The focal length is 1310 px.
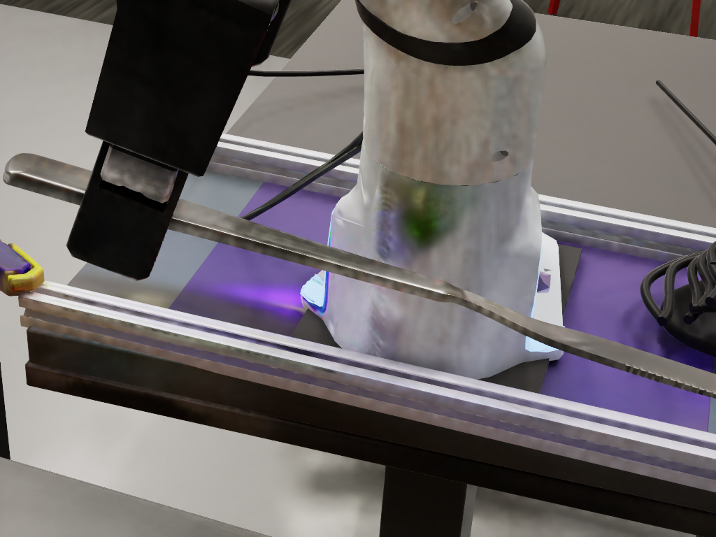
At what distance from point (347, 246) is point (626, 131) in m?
0.521

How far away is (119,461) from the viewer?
197.8 centimetres

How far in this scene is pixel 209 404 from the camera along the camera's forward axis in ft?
2.896

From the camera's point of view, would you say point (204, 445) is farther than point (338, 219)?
Yes

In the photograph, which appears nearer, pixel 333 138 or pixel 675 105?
pixel 333 138

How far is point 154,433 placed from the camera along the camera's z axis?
204.1 cm

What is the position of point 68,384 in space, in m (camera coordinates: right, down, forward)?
(-0.200, 0.080, 0.907)

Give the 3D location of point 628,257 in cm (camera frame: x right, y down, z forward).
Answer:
(21.1, -0.8, 102.3)

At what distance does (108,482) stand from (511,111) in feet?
4.304

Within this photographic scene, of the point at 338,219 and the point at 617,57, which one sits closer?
the point at 338,219

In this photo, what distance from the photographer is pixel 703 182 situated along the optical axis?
120.8 centimetres

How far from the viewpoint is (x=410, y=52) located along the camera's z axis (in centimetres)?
75.7

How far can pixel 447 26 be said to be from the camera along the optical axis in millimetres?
756

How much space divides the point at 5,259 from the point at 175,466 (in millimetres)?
1118

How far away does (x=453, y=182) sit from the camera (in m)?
0.794

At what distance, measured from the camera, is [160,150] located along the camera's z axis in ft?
0.906

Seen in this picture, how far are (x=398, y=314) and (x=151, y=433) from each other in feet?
4.150
